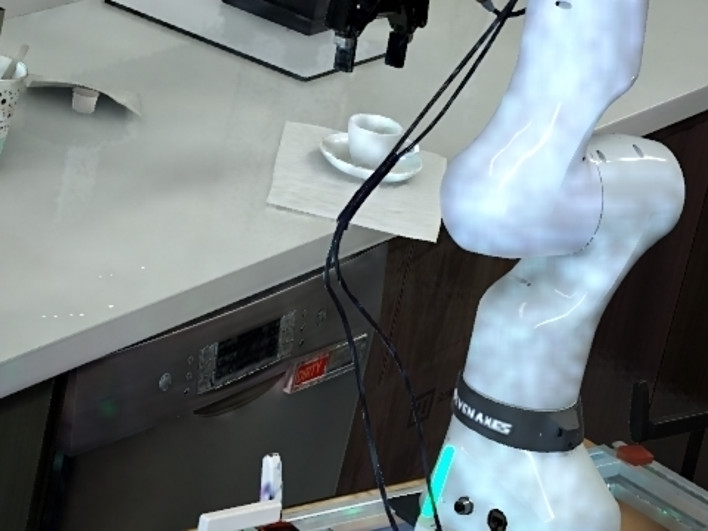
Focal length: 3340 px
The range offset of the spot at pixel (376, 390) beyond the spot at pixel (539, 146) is 83 centimeters.
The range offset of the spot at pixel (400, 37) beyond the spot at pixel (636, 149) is 53 centimeters.
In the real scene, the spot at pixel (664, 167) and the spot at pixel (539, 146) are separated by 16 centimeters, point to point.
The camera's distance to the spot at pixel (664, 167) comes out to 307 centimeters.
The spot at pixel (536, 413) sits 308 centimeters from the camera.
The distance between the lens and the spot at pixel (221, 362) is 339 centimeters.
